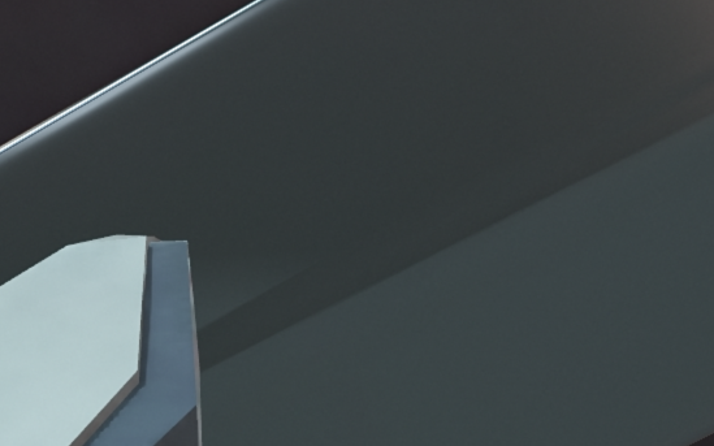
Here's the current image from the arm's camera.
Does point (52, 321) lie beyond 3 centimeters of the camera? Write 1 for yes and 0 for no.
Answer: 1
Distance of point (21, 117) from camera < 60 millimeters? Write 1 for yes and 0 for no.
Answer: 0
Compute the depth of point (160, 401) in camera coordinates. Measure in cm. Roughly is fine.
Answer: 5
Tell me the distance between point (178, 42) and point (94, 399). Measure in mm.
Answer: 50
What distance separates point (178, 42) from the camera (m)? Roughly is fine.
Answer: 0.09
